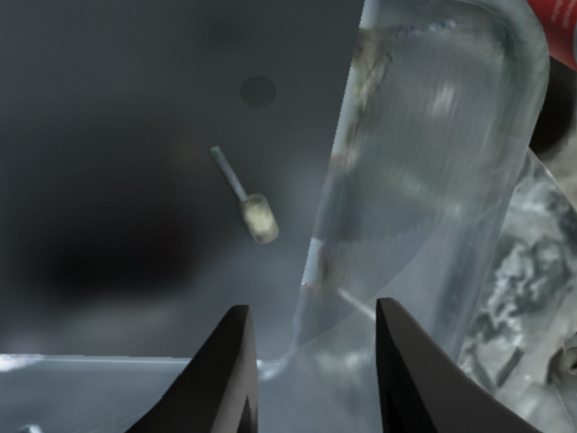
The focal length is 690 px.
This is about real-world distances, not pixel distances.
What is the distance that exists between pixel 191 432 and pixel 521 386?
0.953 ft

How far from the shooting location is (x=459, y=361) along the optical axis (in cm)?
30.8

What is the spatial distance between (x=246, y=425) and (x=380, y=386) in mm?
23

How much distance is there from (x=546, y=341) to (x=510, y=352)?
0.026 metres

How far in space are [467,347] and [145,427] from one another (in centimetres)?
25.5

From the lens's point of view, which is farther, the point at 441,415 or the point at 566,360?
the point at 566,360

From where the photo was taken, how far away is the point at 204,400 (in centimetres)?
8.0

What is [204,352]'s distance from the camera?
0.308ft

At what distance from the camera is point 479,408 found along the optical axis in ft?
0.244

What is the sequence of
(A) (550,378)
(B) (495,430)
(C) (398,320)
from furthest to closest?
(A) (550,378)
(C) (398,320)
(B) (495,430)

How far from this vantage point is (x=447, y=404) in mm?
76

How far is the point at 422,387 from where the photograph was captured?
0.262ft

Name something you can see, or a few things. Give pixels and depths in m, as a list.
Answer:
- small cream cylinder (256, 218): 0.196 m

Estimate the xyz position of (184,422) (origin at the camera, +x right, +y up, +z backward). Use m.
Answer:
(-0.011, -0.022, -0.076)

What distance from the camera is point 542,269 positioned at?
32.5 cm

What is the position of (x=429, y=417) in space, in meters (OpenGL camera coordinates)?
(0.015, -0.021, -0.073)

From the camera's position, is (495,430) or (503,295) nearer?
(495,430)

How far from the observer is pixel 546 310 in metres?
0.330
